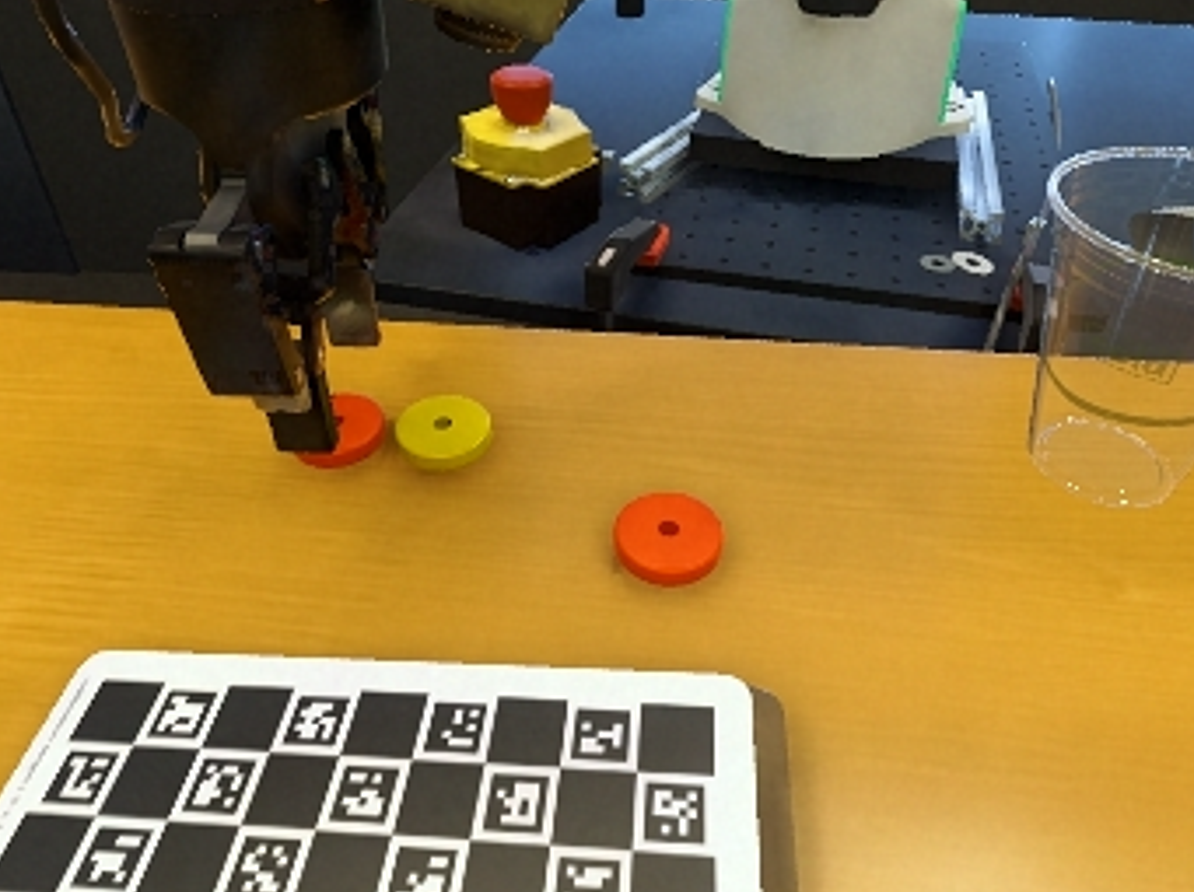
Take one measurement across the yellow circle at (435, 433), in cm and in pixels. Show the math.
Physical size: about 3.6 cm
Opposite edges: (396, 433), (489, 433)
Apparent size = 489 - 396 = 93 px
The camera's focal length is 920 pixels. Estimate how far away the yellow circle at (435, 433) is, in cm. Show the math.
Distance from the camera = focal length * physical size / apparent size = 920 * 3.6 / 93 = 35.6 cm
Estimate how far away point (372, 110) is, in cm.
35.4
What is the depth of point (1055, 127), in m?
0.71
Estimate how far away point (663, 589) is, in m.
0.31
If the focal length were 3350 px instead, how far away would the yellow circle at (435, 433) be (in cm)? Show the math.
Distance from the camera = focal length * physical size / apparent size = 3350 * 3.6 / 93 = 129.7 cm
